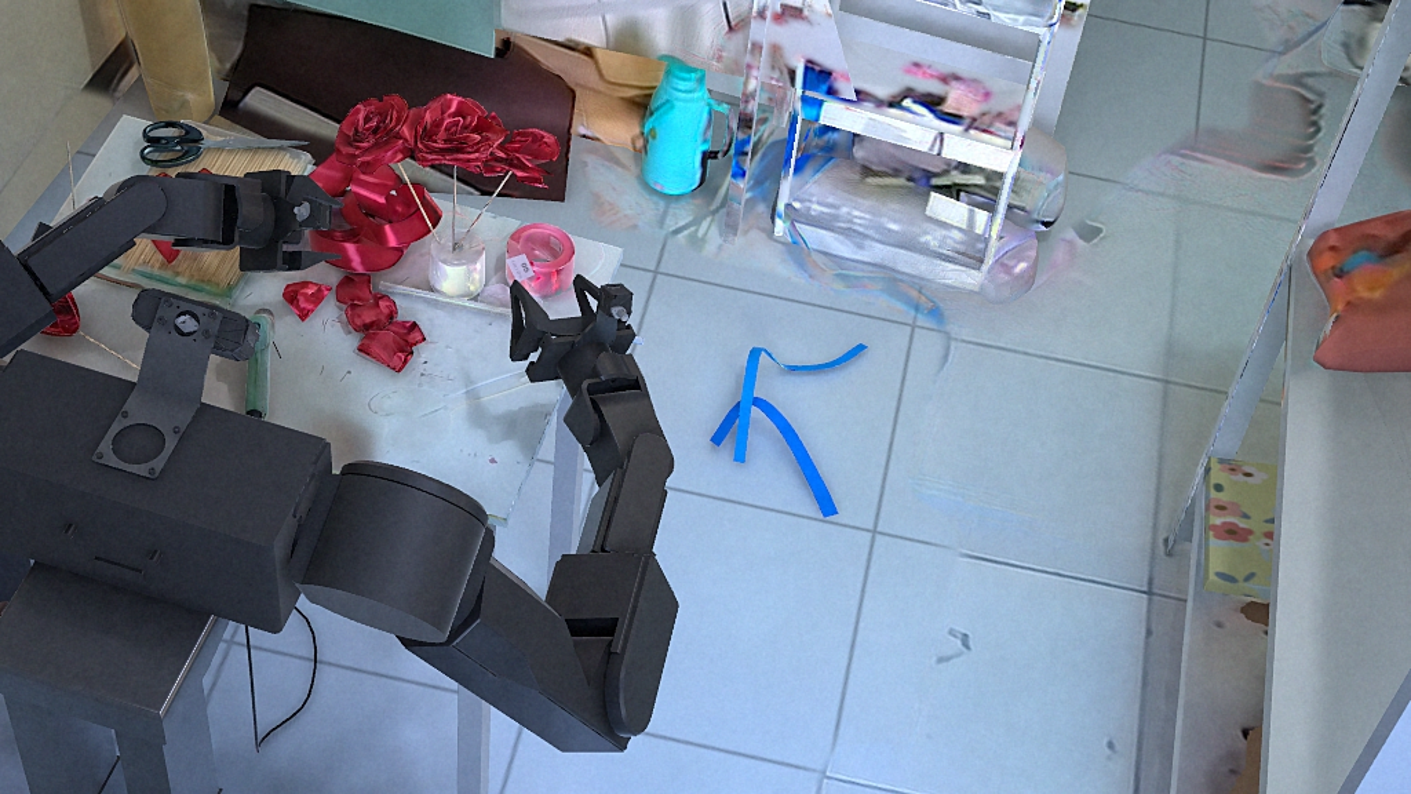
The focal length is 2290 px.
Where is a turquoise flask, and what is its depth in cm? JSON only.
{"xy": [680, 153], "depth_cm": 355.2}
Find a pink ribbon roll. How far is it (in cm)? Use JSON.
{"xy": [547, 280], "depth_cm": 248.5}
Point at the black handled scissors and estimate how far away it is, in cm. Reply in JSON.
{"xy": [185, 159], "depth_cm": 255.7}
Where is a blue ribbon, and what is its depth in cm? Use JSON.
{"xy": [787, 430], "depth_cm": 327.8}
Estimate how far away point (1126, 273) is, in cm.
360.6
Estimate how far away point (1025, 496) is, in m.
3.302
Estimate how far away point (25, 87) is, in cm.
335.7
